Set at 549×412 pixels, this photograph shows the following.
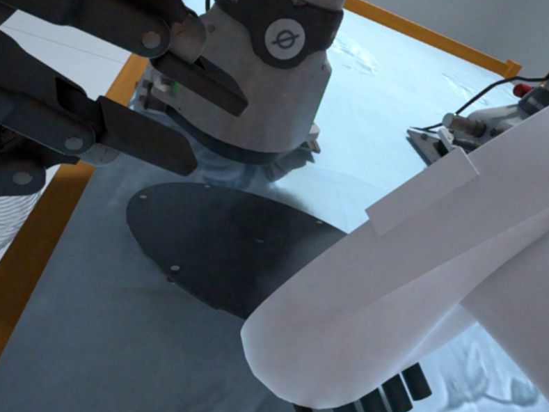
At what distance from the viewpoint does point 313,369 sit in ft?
0.50

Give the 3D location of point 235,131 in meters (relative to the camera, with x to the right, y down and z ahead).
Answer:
(-0.035, -0.071, 0.385)

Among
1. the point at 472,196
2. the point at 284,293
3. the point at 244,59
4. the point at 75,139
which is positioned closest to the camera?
the point at 472,196

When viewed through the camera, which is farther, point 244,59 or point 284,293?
point 244,59

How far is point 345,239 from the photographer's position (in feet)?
0.41

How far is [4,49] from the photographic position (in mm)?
121

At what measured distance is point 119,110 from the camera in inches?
5.81

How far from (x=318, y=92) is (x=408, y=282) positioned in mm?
335

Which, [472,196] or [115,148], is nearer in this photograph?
[472,196]

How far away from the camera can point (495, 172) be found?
0.10m

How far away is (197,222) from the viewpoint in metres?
0.29

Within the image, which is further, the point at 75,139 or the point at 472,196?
the point at 75,139

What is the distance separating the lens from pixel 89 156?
5.48 inches

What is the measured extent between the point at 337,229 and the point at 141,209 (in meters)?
0.15

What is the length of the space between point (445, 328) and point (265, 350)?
8.4 centimetres

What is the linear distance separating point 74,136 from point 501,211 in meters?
0.12

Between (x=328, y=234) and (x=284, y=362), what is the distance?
156 mm

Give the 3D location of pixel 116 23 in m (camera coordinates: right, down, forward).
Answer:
(-0.041, -0.048, 0.109)

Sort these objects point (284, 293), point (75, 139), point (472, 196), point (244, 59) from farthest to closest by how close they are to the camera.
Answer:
point (244, 59) → point (284, 293) → point (75, 139) → point (472, 196)

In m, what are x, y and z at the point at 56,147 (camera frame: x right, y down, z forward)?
(-0.066, -0.018, 0.129)

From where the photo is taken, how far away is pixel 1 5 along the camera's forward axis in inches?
3.93

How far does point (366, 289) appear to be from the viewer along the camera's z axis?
0.12 m

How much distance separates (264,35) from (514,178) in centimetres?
28.7
